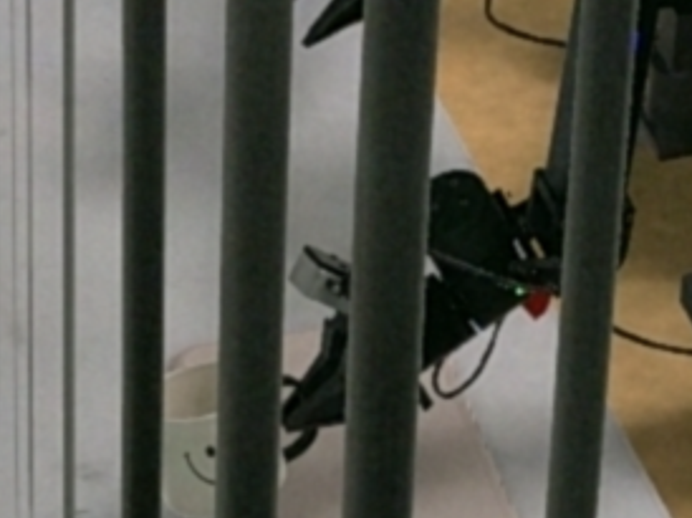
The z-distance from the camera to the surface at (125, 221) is 11 ft.
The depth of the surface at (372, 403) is 9 ft.
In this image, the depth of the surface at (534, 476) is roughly 14 ft.
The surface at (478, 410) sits 14 ft from the camera.
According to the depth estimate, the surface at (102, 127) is 15 ft from the camera.
